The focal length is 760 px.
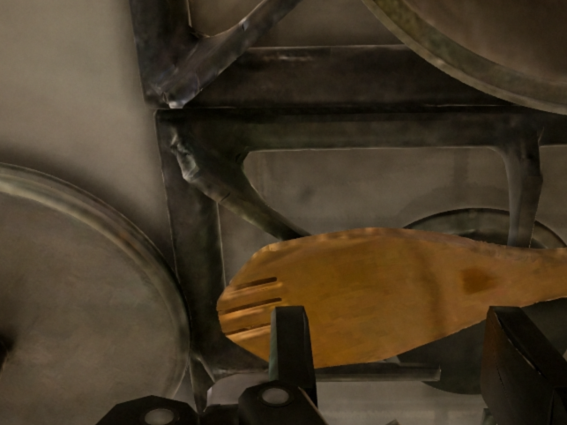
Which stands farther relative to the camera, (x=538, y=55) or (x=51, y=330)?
(x=51, y=330)

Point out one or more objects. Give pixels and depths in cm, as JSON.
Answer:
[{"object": "burner grate", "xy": [189, 82], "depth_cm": 24.6}]

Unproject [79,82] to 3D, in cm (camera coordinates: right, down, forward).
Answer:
(-7.4, -4.7, 27.7)

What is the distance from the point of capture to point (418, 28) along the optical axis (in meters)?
0.176

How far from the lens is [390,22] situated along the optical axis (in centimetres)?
17.2

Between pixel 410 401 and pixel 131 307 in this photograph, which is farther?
pixel 410 401

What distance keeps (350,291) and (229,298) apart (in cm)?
4.5

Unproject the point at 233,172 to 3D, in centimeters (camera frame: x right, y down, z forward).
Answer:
(-1.8, -1.5, 27.7)

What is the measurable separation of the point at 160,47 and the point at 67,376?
5.77 inches

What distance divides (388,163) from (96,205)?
12.3cm

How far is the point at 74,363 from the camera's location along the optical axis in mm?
315

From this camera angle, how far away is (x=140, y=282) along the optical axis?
0.976 feet

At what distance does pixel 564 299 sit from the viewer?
1.062 feet

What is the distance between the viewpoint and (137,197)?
30.4 cm

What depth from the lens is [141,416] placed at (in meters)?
0.115

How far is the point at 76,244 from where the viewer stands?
0.940 ft

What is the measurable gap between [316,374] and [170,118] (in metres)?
0.122
